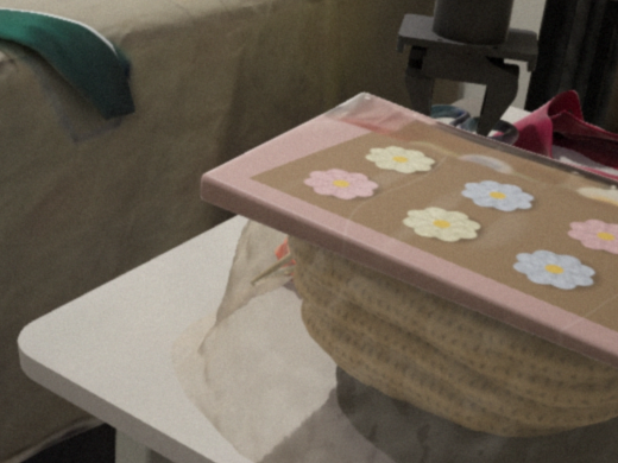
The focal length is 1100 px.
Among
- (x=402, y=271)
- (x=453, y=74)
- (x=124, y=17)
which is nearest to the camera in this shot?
(x=402, y=271)

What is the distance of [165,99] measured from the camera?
1180 millimetres

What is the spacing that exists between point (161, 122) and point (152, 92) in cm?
4.1

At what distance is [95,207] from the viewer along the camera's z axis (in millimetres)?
1162

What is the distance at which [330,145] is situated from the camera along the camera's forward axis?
23.23 inches

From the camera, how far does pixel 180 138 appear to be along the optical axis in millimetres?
1221

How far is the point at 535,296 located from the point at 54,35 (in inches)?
27.44

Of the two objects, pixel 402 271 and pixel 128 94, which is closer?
pixel 402 271

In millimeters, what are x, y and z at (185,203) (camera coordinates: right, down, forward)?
(-143, -33, 1273)

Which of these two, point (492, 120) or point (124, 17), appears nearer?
point (492, 120)

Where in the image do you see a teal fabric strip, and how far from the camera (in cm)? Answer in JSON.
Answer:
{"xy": [101, 76], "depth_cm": 107.9}

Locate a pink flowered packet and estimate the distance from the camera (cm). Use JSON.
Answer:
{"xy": [541, 268], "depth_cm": 49.1}

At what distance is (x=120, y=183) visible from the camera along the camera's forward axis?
1.176m

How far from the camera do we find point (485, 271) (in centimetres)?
48.3

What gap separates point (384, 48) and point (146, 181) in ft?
1.398

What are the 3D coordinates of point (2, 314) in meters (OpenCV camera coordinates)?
(-0.316, 0.085, 1.124)

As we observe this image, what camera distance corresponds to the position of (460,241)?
1.661 ft

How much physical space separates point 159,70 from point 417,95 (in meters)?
0.417

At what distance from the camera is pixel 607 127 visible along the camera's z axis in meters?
1.333
